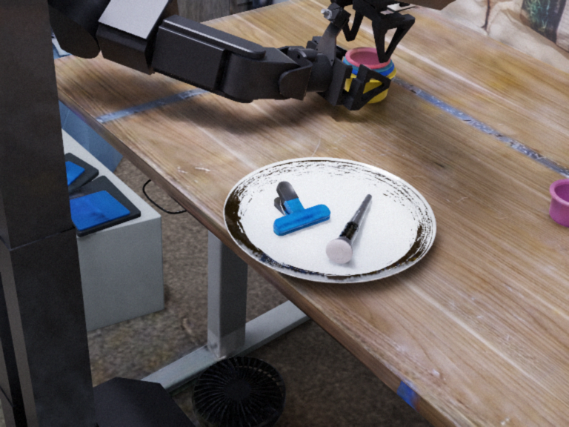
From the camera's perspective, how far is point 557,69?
1.49 metres

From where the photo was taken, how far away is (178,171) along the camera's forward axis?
45.88 inches

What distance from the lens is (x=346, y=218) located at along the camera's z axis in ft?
3.58

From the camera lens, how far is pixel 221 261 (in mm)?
1873

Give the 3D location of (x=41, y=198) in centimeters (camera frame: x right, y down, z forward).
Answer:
(-25.4, -1.6, 90.4)

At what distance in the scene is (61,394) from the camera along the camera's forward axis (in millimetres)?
1067

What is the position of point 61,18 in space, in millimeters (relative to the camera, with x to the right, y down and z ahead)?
(-312, -273, 1209)

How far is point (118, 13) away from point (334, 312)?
1.793 ft

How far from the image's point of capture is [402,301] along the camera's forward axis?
975mm

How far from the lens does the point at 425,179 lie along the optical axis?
1.18 m

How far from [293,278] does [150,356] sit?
1.17 meters

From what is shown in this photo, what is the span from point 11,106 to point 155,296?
1.38 m

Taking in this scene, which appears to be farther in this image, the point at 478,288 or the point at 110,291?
the point at 110,291

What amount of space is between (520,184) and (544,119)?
0.20 meters

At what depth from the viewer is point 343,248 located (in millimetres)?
1000

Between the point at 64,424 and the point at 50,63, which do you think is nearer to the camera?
the point at 50,63

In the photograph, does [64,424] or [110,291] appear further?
[110,291]
